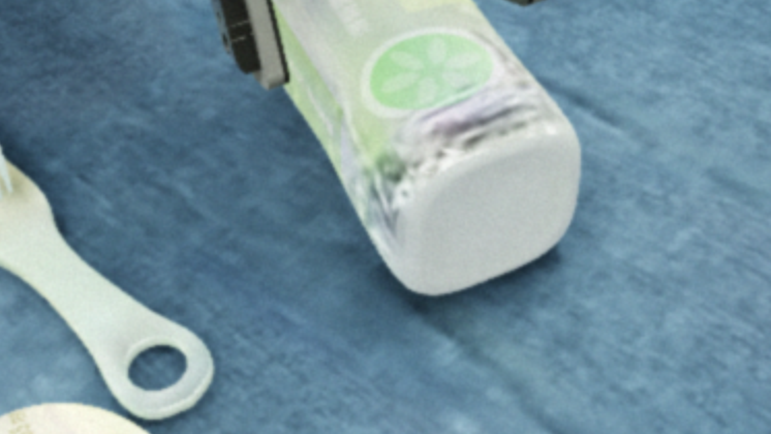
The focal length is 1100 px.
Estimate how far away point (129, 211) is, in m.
0.361
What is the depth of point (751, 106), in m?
0.356
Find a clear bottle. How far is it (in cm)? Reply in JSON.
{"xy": [439, 127], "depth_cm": 29.1}
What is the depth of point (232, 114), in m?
0.384
